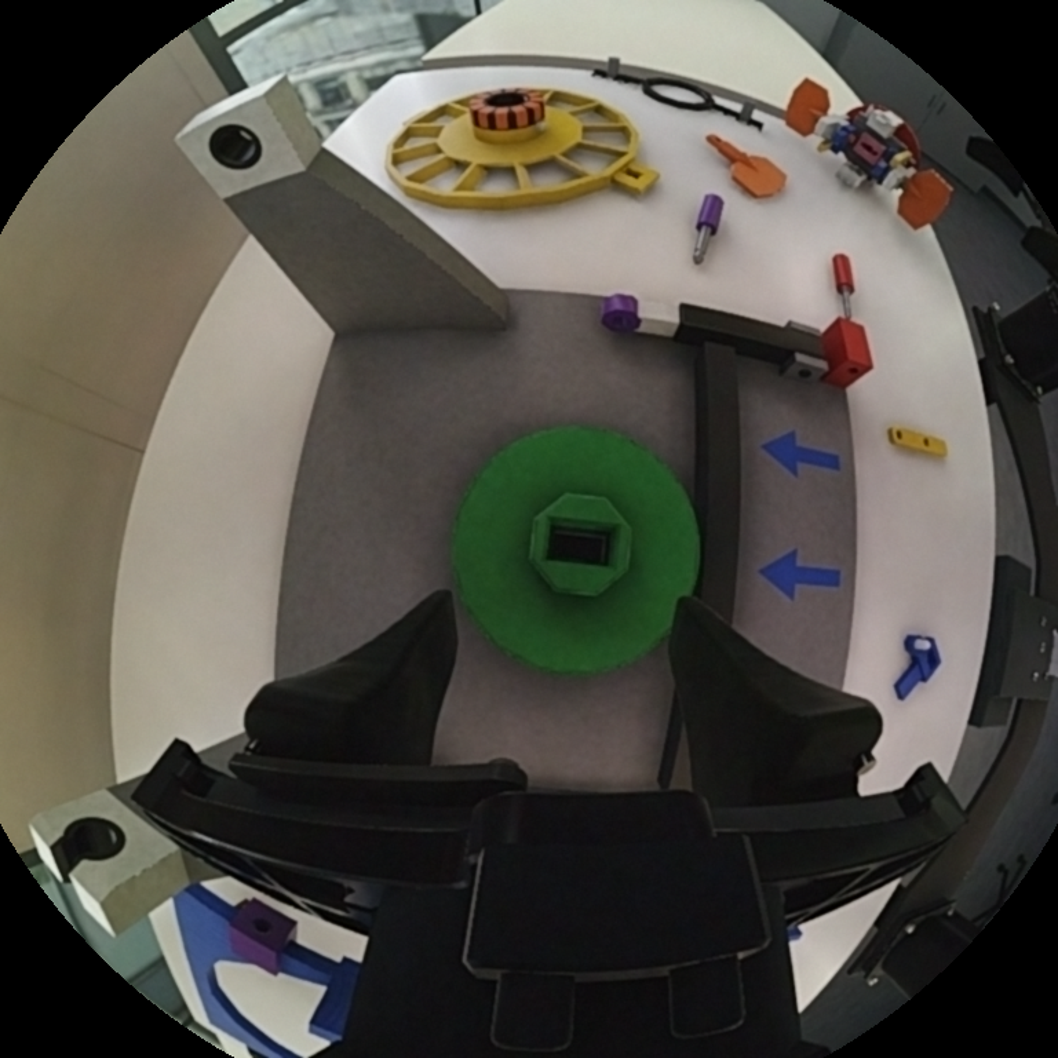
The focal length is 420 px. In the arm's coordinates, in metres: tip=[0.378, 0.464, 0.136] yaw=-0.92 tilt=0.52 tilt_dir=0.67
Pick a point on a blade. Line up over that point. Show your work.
Blade: at (756, 174)
Where the gripper would land: (559, 609)
Gap right in the image ≈ 0.173 m
Gap up in the image ≈ 0.363 m
Image right, in the arm's axes = (cos(yaw), sin(yaw)) = (cos(-0.92), sin(-0.92)) = (0.606, -0.796)
Image up, in the arm's axes = (-sin(yaw), cos(yaw)) = (0.796, 0.606)
Move = gap right * image right + gap up * image up = 0.173 * (0.606, -0.796) + 0.363 * (0.796, 0.606) = (0.394, 0.082) m
Target = tip + move = (0.378, 0.464) + (0.394, 0.082) = (0.772, 0.546) m
Distance to move = sqrt(0.394^2 + 0.082^2) = 0.402 m
Lined up before moving (within 0.02 m)? 0.402 >= 0.02, so no
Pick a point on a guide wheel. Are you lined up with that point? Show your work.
Guide wheel: at (521, 117)
Where the gripper would land: (559, 609)
Gap right in the image ≈ -0.035 m
Gap up in the image ≈ 0.358 m
Image right, in the arm's axes = (cos(yaw), sin(yaw)) = (cos(-0.92), sin(-0.92)) = (0.606, -0.796)
Image up, in the arm's axes = (-sin(yaw), cos(yaw)) = (0.796, 0.606)
Move = gap right * image right + gap up * image up = -0.035 * (0.606, -0.796) + 0.358 * (0.796, 0.606) = (0.264, 0.245) m
Target = tip + move = (0.378, 0.464) + (0.264, 0.245) = (0.642, 0.709) m
Distance to move = sqrt(0.264^2 + 0.245^2) = 0.360 m
Lined up (within 0.02 m)? 0.360 >= 0.02, so no
